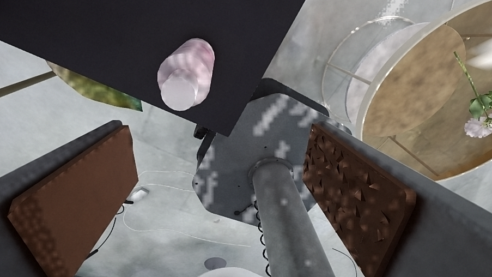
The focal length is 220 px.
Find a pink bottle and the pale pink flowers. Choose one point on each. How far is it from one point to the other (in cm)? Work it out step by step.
Pink bottle: pixel (195, 59), depth ~ 15.5 cm
Pale pink flowers: pixel (474, 131), depth ~ 65.6 cm
Gap in the image plane ~ 76.7 cm
Depth gap = 65.6 - 15.5 = 50.1 cm
Distance = sqrt(gap in the image plane**2 + depth gap**2) = sqrt(76.7**2 + 50.1**2) = 91.6 cm
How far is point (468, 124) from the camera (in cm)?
67.5
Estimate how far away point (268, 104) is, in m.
0.735
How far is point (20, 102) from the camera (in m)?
1.059
